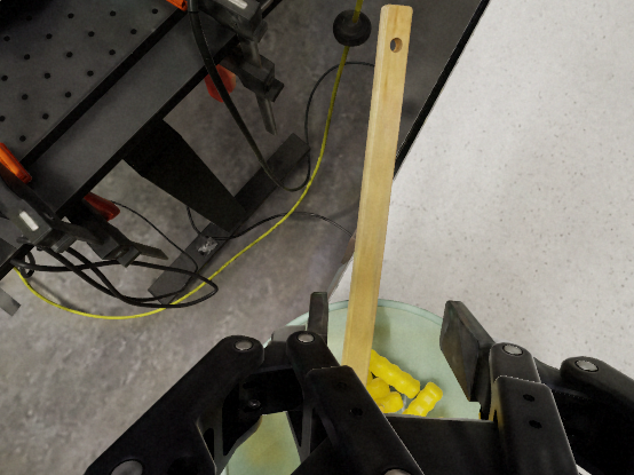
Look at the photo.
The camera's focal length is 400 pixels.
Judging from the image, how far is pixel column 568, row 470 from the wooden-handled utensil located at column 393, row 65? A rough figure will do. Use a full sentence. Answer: The direct distance between pixel column 568, row 470 and the wooden-handled utensil located at column 393, row 65 works out to 15 cm.
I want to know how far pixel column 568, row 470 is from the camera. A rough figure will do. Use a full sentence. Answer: Along the camera's viewing axis, pixel column 568, row 470 is 7 cm out.
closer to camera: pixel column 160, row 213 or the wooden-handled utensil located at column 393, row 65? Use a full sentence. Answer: Of pixel column 160, row 213 and the wooden-handled utensil located at column 393, row 65, the shallower in depth is the wooden-handled utensil located at column 393, row 65.
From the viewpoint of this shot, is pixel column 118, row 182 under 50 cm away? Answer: No
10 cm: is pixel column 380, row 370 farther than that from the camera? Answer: Yes
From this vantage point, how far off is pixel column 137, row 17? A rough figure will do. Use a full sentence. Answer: The camera is separated from pixel column 137, row 17 by 33 cm.
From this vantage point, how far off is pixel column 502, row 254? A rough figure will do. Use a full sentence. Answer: From the lens, pixel column 502, row 254 is about 32 cm away.
